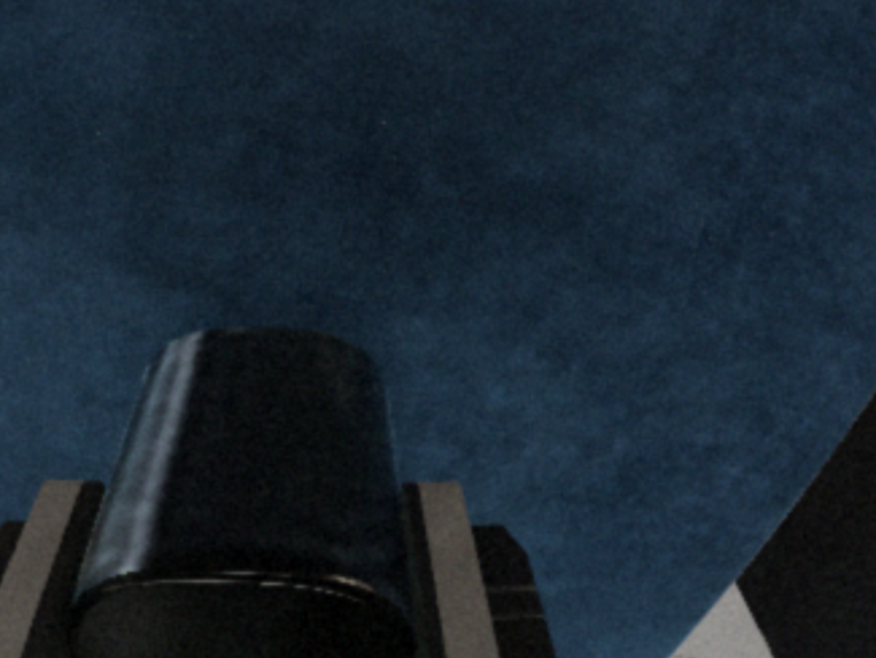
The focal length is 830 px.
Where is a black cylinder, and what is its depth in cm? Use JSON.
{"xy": [314, 618], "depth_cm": 8.0}
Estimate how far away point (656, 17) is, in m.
0.123
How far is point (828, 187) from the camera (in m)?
0.138
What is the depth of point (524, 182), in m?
0.140
